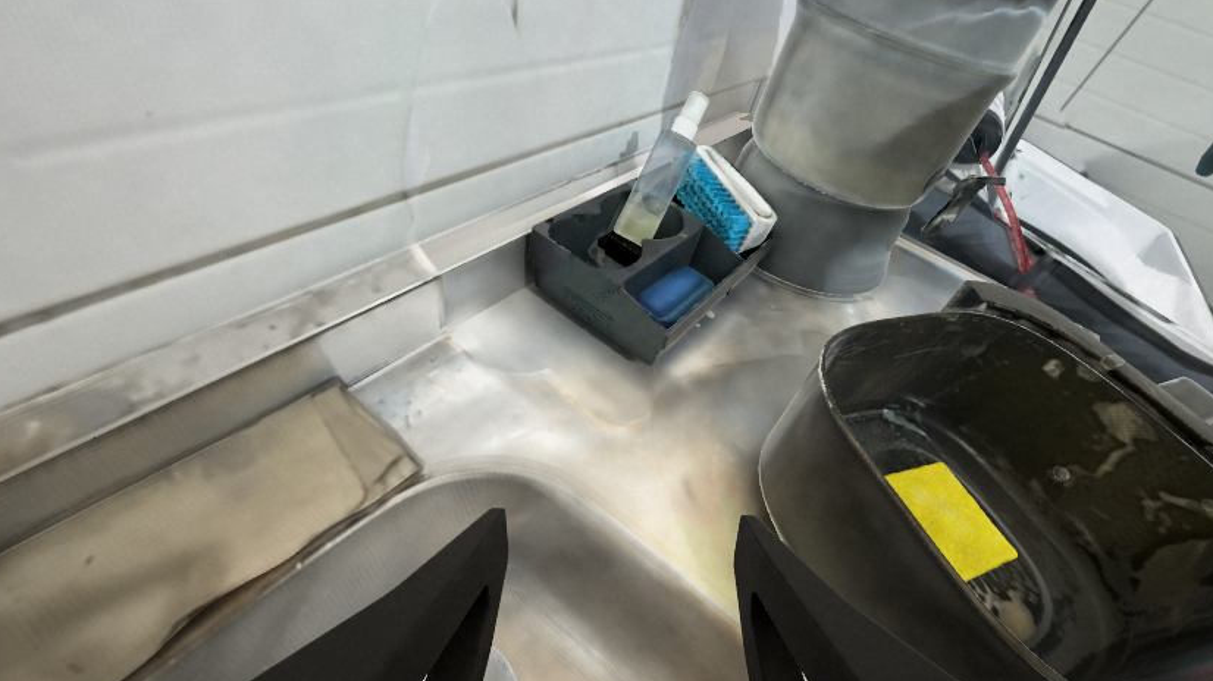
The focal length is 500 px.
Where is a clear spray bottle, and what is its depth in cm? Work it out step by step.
Position in the image: (649, 215)
Edges: (628, 240), (681, 135)
Apparent size = sqrt((681 - 628)**2 + (240 - 135)**2) = 118 px
True size ~ 10.9 cm
Depth = focal length * true size / apparent size = 500 * 10.9 / 118 = 46.2 cm
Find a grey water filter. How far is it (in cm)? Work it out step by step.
Position in the image: (821, 151)
Edges: (826, 293), (917, 47)
Apparent size = sqrt((917 - 826)**2 + (293 - 47)**2) = 262 px
True size ~ 24.2 cm
Depth = focal length * true size / apparent size = 500 * 24.2 / 262 = 46.2 cm
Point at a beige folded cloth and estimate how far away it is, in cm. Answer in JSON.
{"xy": [62, 620], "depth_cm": 22.7}
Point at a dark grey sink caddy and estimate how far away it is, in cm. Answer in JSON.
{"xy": [595, 261], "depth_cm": 49.8}
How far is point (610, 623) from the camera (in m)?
0.365
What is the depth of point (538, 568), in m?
0.385
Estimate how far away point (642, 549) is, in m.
0.323
